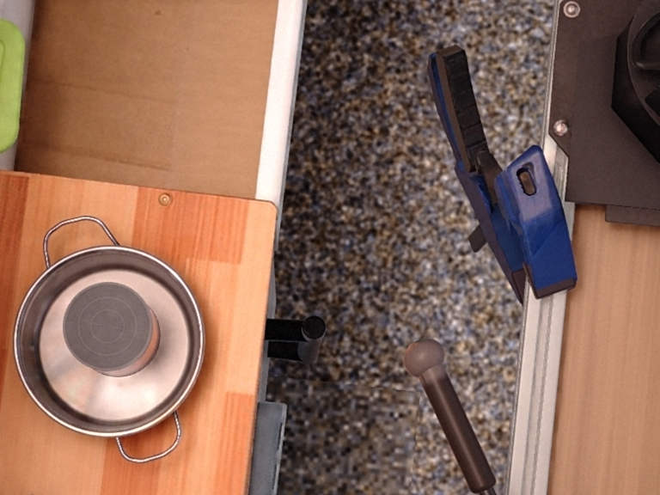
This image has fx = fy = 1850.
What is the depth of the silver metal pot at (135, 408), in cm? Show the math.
Actual size: about 9.9 cm
Opposite edges: (78, 432), (143, 251)
Apparent size = sqrt((143 - 78)^2 + (432 - 251)^2) = 192 px
Distance from the camera = focal length * actual size / apparent size = 1850 * 9.9 / 192 = 95.4 cm
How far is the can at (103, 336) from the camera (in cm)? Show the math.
Actual size: about 4.4 cm
Opposite edges: (79, 361), (142, 299)
Apparent size = sqrt((142 - 79)^2 + (361 - 299)^2) = 88 px
Distance from the camera = focal length * actual size / apparent size = 1850 * 4.4 / 88 = 92.5 cm
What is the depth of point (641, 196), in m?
0.972
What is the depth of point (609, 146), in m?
0.974
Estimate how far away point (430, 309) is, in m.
1.520
